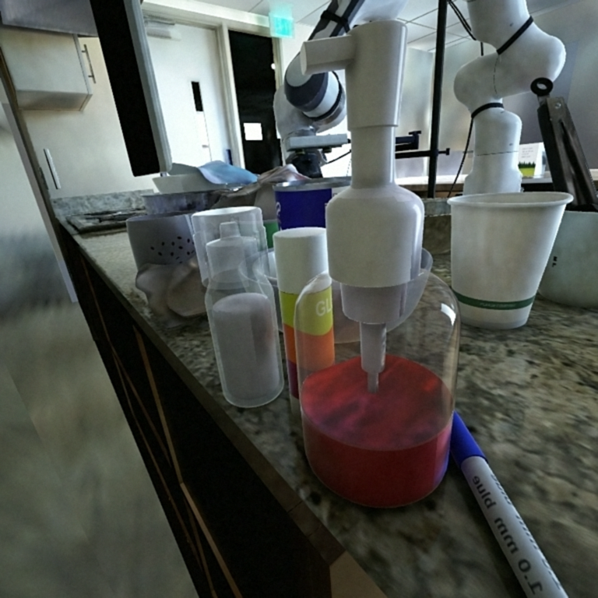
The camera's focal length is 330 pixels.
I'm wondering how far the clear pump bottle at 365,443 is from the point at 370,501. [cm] 3.3
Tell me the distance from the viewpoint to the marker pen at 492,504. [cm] 13.3
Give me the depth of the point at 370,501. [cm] 14.3
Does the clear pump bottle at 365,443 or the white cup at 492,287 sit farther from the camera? white cup
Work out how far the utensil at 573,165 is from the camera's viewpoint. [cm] 34.0
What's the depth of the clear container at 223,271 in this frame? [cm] 18.2
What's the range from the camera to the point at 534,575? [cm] 11.0
